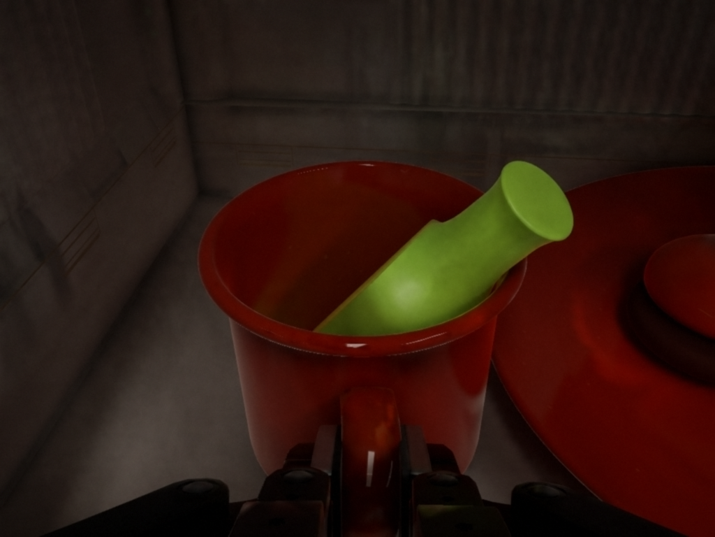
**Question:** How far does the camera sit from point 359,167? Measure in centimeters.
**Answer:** The camera is 21.6cm from point 359,167.

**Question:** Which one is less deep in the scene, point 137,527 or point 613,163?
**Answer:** Pretty sure it's point 137,527.

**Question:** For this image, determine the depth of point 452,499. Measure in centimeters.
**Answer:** The depth is 11.3cm.

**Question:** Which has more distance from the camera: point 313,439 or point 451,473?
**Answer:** Point 313,439, I'd say.

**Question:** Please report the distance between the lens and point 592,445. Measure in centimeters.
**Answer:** It's roughly 20.9cm from the lens.

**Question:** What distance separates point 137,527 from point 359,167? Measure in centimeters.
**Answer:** Around 14.1cm, point to point.

